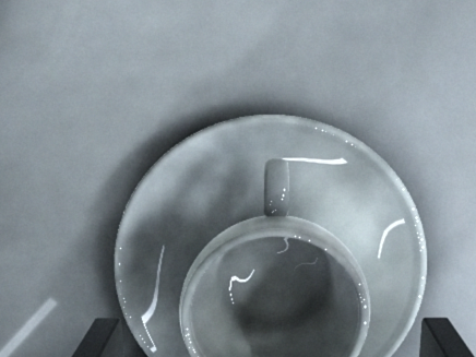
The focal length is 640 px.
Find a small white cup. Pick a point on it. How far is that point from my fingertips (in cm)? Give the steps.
Where the fingertips would meet: at (270, 331), depth ~ 19.7 cm
Small white cup: at (256, 282), depth ~ 25.8 cm
Ahead = object depth - fingertip depth = 25.8 - 19.7 = 6.1 cm
Right of the fingertips ~ -0.5 cm
Down from the fingertips ~ -0.9 cm
Straight-line distance = sqrt(ahead**2 + right**2 + down**2) = sqrt(6.1**2 + (-0.5)**2 + (-0.9)**2) = 6.2 cm
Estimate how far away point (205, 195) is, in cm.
25.2
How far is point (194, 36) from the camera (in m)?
0.245
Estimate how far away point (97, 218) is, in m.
0.262
